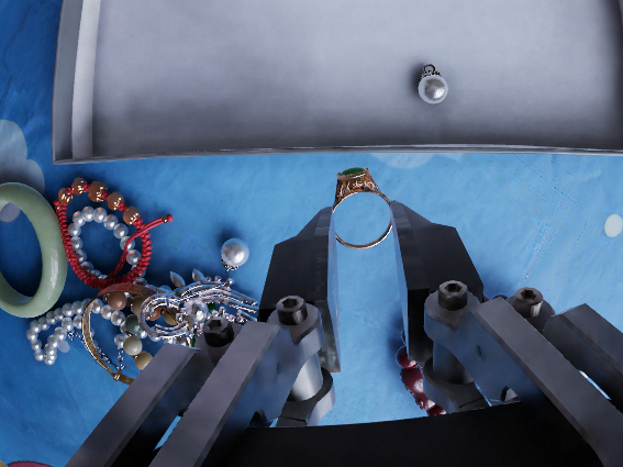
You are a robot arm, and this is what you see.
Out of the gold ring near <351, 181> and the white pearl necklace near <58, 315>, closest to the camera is the gold ring.
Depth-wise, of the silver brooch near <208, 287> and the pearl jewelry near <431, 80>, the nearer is the pearl jewelry.
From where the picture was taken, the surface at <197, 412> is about 4.6 cm away.
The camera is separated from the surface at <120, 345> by 20.8 cm.
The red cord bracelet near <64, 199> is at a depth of 20.0 cm.
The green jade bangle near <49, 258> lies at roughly 19.5 cm from the camera.
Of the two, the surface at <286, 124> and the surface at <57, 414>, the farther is the surface at <57, 414>.
